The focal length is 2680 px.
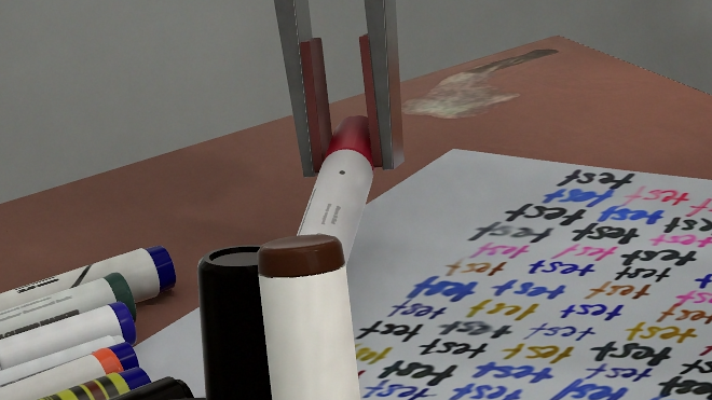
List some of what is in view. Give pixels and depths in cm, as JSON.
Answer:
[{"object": "white marker", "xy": [317, 276], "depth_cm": 45.8}]

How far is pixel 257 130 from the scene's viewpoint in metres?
1.017

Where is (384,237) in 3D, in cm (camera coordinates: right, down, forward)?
(0.9, 1.2, 88.8)

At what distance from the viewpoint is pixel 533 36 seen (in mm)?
1585

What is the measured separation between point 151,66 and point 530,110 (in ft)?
1.710

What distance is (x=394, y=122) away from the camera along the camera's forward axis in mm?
845

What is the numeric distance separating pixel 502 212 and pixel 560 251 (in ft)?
0.146

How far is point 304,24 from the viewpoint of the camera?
0.852m

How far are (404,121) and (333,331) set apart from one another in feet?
1.785

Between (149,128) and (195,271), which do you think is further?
(149,128)

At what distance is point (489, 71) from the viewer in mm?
1042

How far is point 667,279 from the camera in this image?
2.686ft

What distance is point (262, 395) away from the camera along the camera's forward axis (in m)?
0.474

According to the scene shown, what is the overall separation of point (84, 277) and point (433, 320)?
11.8 centimetres

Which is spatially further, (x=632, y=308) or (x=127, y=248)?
(x=127, y=248)

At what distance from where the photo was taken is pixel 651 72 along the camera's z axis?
3.315 feet

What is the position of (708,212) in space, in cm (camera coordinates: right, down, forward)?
(11.3, 0.4, 86.5)

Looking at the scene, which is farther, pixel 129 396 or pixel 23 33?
pixel 23 33
